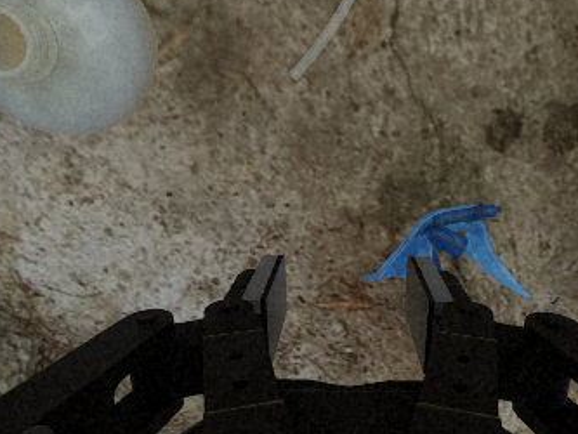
the white plastic bottle vert. offset from the tool axis, wrist cam ... up: 8 centimeters
Fingers up or down in cam image for the spot at x=283, y=143 ... up
camera-to-white plastic bottle distance ... 19 centimeters
lateral move to align with the white plastic bottle ... left: 11 centimeters
forward fingertip travel left to the spot at x=283, y=143 ... 14 centimeters
